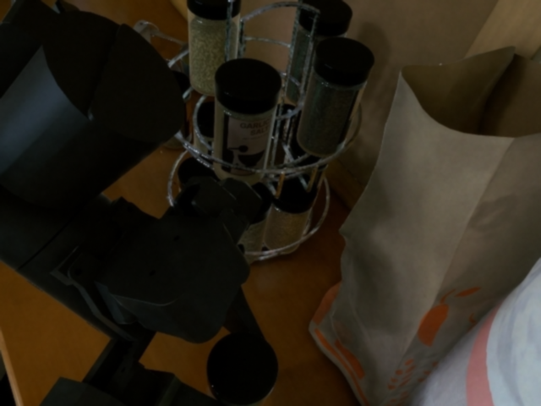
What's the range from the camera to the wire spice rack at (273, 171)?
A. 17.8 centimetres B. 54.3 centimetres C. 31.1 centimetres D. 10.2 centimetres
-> C
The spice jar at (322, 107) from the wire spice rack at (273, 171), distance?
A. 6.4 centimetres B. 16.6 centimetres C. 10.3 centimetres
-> A
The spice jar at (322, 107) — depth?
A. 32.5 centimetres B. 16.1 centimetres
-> A
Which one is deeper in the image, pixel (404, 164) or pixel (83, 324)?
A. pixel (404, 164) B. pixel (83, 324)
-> B
